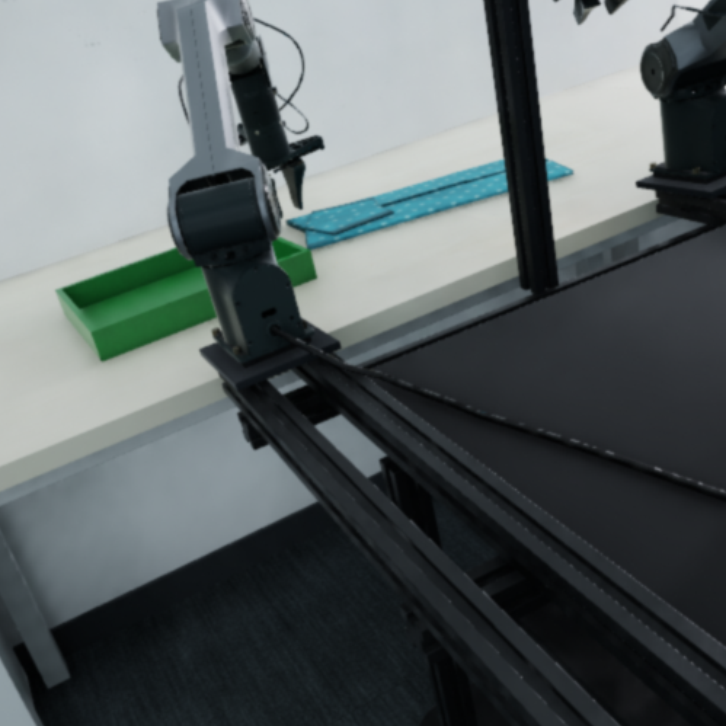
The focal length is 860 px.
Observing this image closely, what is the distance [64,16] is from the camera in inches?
53.60

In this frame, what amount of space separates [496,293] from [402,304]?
0.177 m

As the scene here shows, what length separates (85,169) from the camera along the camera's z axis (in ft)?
4.734

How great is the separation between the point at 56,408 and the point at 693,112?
0.790m

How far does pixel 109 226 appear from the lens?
4.889 ft

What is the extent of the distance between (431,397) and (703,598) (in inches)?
12.20

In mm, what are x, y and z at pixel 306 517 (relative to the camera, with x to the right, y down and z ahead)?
(-123, 335, 1862)

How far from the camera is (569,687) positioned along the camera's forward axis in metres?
0.424

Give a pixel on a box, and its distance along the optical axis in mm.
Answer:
(162, 300), 1150 mm

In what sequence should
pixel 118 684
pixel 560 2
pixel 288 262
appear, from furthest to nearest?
pixel 560 2, pixel 118 684, pixel 288 262

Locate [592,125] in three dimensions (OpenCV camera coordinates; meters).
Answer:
(0.402, -0.414, 1.529)

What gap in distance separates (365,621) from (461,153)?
34.59 inches

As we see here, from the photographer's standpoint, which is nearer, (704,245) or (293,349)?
(293,349)

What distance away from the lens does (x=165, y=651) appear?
1648 mm

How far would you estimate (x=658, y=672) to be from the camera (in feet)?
1.461

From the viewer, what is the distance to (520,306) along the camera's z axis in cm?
92.9

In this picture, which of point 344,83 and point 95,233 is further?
point 344,83

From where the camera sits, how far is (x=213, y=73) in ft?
2.801
